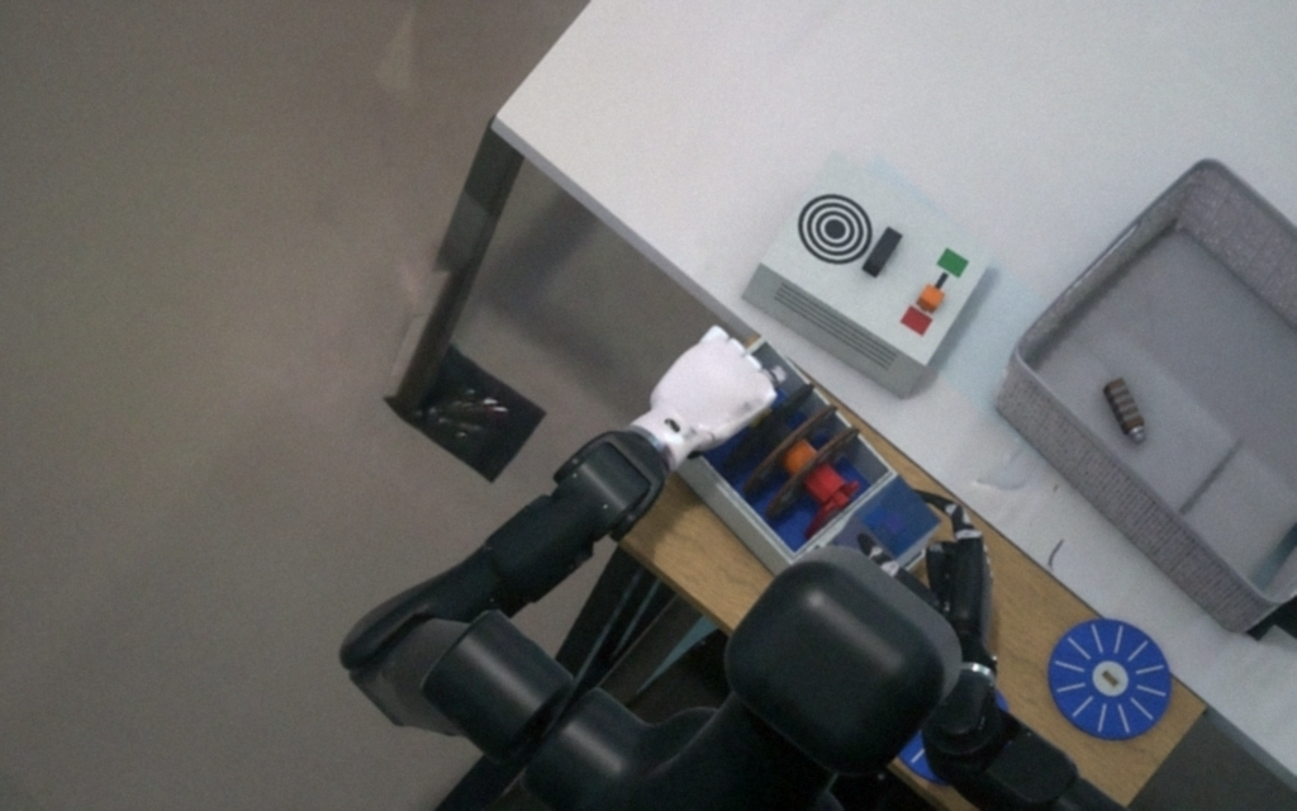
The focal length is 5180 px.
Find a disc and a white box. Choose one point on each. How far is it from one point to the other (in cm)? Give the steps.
Disc: at (1135, 651), depth ≈ 457.9 cm
White box: at (875, 265), depth ≈ 455.8 cm
Difference across the image ≈ 41.1 cm
Depth difference = 457.9 − 455.8 = 2.1 cm
Total distance = √(difference across the image² + depth difference²) = √(41.1² + 2.1²) = 41.2 cm
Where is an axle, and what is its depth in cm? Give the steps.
Location: (770, 426)
Edge pixels: (725, 470), (815, 387)
Span in the image = √((815 − 725)² + (470 − 387)²) = 122 px
Actual span ≈ 10.7 cm
Distance = focal length × actual span ÷ span in the image = 5180 × 10.7 ÷ 122 = 454.3 cm
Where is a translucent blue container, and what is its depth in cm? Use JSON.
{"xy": [901, 531], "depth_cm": 444.2}
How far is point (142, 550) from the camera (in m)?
5.24
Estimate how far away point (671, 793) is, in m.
3.92
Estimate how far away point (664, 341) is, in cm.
544.3
